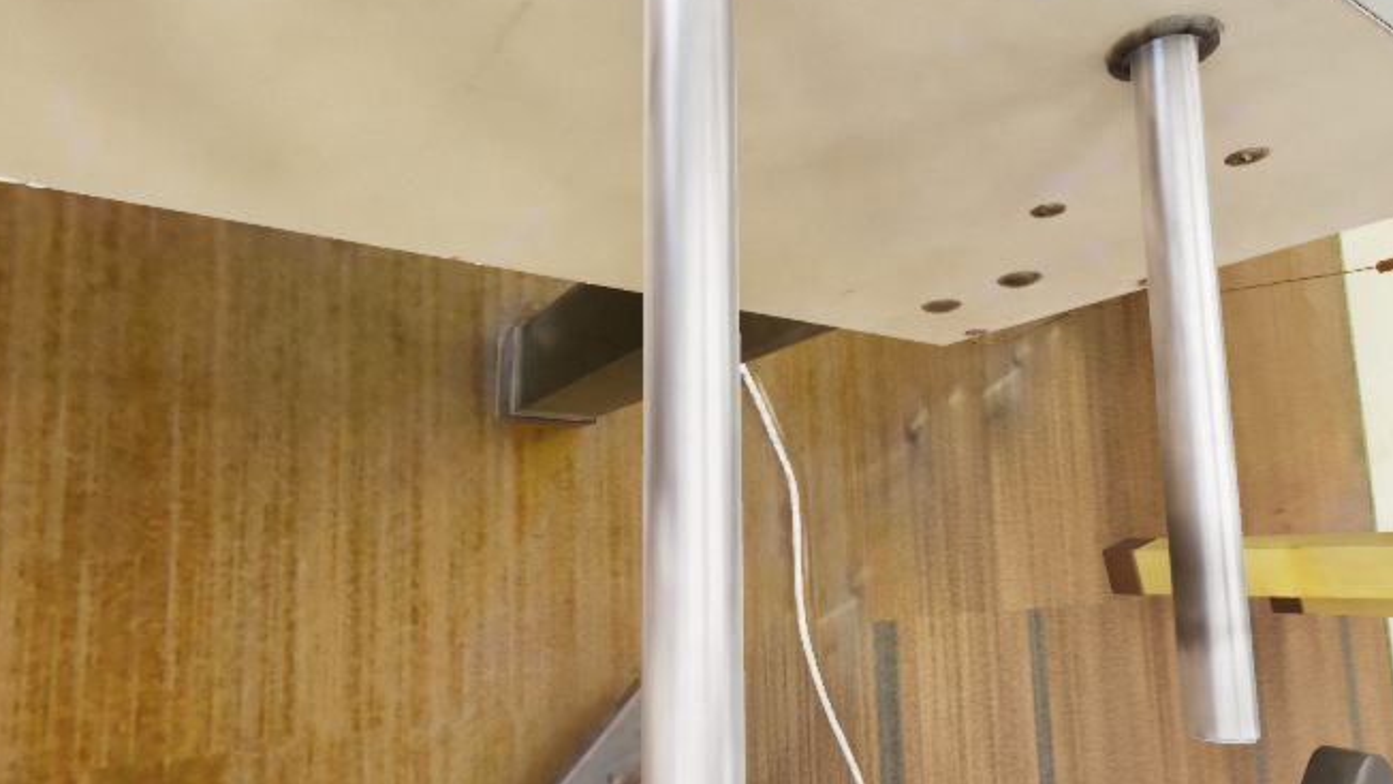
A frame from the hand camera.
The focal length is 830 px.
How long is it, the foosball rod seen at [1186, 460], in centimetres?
Approx. 17.7 cm.
